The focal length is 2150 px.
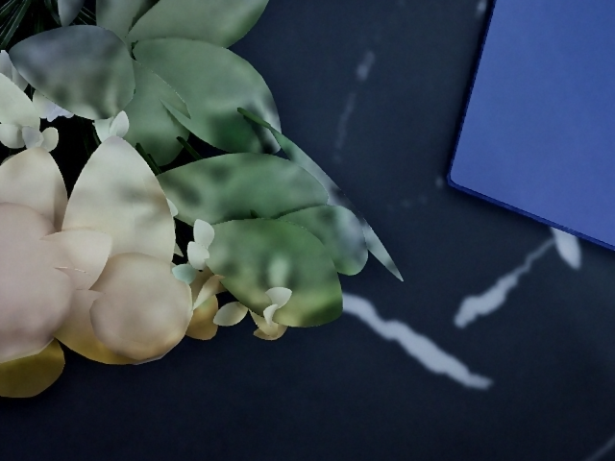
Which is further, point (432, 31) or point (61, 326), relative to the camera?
point (432, 31)

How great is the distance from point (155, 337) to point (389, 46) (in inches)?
7.01

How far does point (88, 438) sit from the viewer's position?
2.452 ft

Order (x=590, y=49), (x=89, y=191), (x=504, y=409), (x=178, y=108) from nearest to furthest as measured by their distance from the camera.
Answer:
(x=89, y=191), (x=178, y=108), (x=504, y=409), (x=590, y=49)

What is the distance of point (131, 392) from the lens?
2.482 ft

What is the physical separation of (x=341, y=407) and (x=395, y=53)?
143mm

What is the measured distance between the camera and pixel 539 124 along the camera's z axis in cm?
82.7

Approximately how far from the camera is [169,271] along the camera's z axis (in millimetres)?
715

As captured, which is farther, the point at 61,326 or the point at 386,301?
the point at 386,301

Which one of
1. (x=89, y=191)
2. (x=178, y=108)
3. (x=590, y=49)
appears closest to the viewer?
(x=89, y=191)

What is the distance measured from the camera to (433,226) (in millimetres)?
808

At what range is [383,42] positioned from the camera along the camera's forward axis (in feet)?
2.71

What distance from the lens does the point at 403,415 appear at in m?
0.78

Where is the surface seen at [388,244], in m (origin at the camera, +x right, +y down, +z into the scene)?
(0.030, 0.005, 0.800)

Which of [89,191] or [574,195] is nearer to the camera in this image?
[89,191]

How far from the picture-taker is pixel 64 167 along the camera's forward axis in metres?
0.78

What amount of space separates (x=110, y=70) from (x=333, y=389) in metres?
0.15

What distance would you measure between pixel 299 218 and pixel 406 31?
12.8 cm

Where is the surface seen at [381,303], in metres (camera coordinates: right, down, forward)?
(0.027, 0.027, 0.792)

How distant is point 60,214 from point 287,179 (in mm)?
82

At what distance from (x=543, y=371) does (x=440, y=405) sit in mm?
44

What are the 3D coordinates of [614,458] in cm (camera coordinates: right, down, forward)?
(11.4, 8.5, 79.7)

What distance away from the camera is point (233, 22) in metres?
0.76
